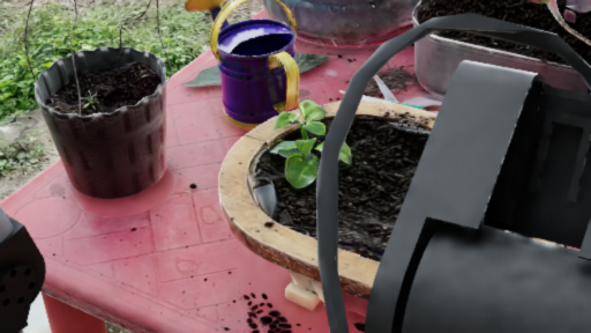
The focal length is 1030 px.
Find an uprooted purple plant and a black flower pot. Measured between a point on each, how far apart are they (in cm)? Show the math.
Uprooted purple plant: at (568, 28), depth ~ 100.3 cm
Black flower pot: at (98, 98), depth ~ 106.2 cm
Gap in the image plane ~ 47.3 cm
Depth gap = 106.2 - 100.3 = 5.9 cm
Distance = sqrt(gap in the image plane**2 + depth gap**2) = sqrt(47.3**2 + 5.9**2) = 47.7 cm
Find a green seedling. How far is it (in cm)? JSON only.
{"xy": [297, 171], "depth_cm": 90.0}
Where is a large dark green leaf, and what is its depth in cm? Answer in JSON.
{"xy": [210, 74], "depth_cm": 125.3}
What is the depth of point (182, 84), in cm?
123.2
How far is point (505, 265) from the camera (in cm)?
35.0
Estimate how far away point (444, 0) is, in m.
1.163
